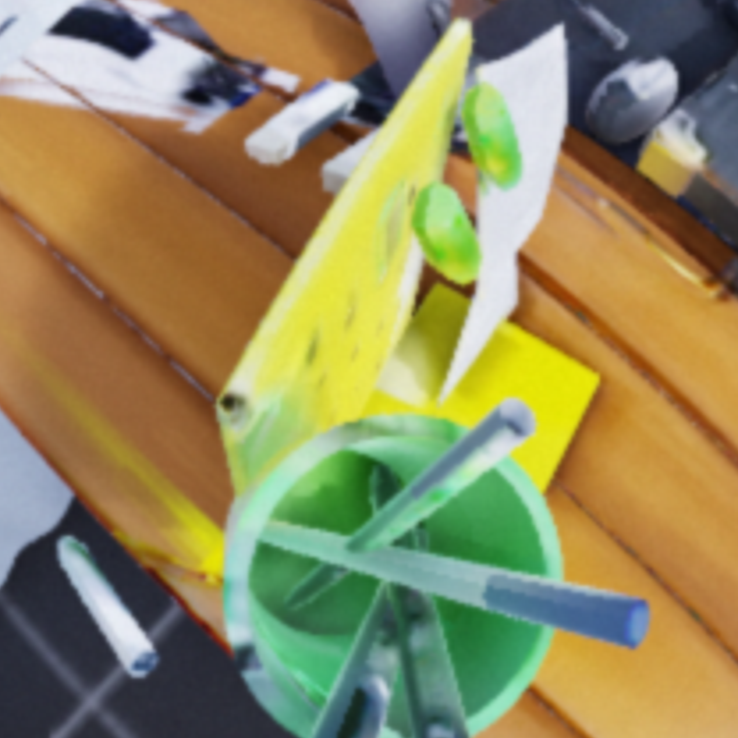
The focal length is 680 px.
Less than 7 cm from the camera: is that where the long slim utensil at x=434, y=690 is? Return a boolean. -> false
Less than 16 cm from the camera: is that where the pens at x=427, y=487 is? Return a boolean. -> true
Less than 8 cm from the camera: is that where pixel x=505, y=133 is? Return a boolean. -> false
